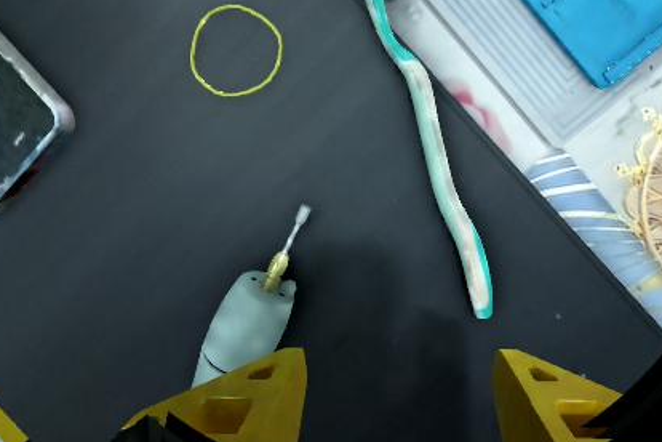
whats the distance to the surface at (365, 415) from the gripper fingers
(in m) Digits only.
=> 0.132
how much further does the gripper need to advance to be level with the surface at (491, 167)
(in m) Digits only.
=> 0.107
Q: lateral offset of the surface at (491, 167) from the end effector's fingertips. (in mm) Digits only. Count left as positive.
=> -48
